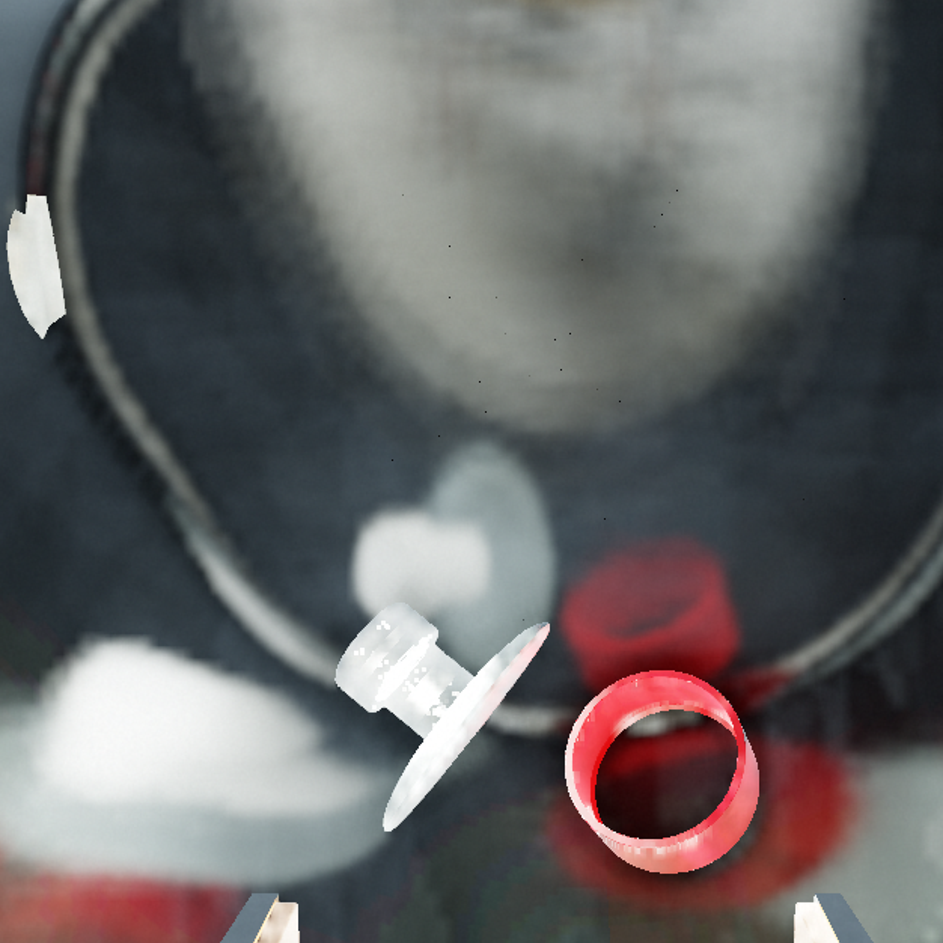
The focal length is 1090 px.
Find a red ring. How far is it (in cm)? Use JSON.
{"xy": [592, 749], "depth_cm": 33.0}
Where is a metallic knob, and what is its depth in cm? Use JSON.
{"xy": [387, 651], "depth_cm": 28.8}
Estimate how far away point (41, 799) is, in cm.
22.3
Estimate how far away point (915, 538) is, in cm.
29.6
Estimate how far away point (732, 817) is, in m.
0.296
